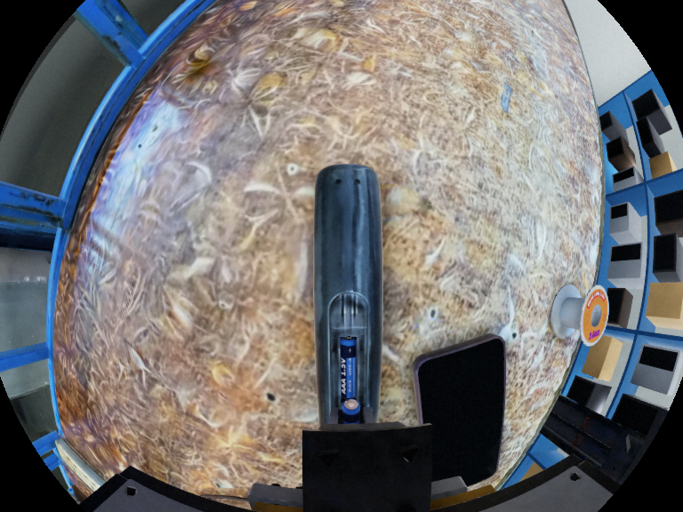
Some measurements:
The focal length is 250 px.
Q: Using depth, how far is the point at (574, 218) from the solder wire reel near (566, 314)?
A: About 10.1 centimetres.
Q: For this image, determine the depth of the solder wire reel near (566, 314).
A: Looks like 15.8 centimetres.
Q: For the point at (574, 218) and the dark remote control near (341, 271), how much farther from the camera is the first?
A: The point at (574, 218) sits 3.0 centimetres further back.
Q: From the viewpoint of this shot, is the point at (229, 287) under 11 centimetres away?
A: No.
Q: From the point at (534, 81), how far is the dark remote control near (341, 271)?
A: Estimated: 33.1 centimetres.
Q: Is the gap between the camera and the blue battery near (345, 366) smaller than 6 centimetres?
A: No.
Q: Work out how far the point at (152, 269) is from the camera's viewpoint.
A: I'd say 17.4 centimetres.
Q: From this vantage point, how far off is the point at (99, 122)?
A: 16.7 centimetres.
